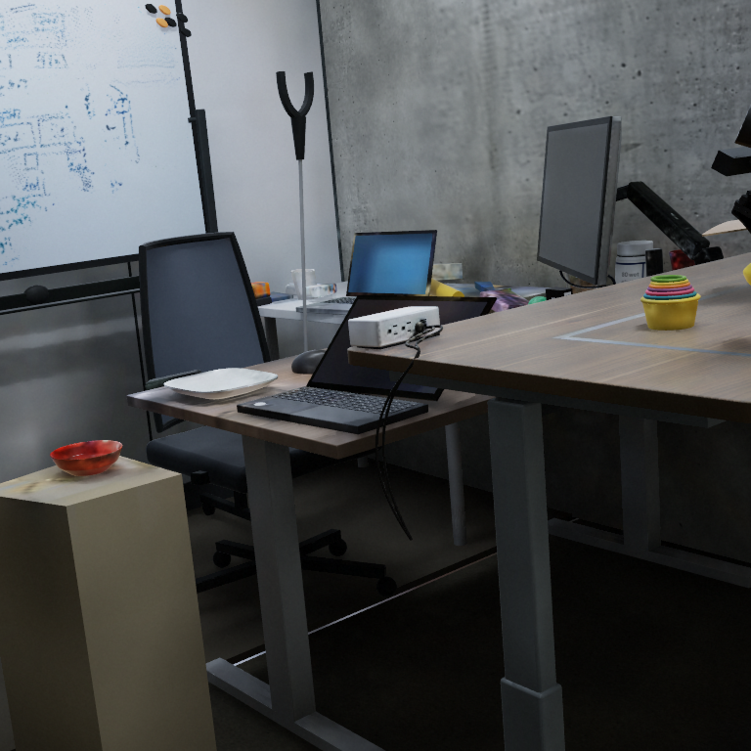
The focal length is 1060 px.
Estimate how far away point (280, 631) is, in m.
2.203
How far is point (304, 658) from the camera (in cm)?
222.9
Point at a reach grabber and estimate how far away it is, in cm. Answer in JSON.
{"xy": [283, 92], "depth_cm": 262.2}
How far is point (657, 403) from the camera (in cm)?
125.5
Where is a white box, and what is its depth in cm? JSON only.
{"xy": [425, 323], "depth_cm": 174.3}
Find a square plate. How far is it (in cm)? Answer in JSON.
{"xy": [201, 388], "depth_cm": 237.1}
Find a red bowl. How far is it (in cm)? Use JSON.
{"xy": [95, 455], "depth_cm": 223.3}
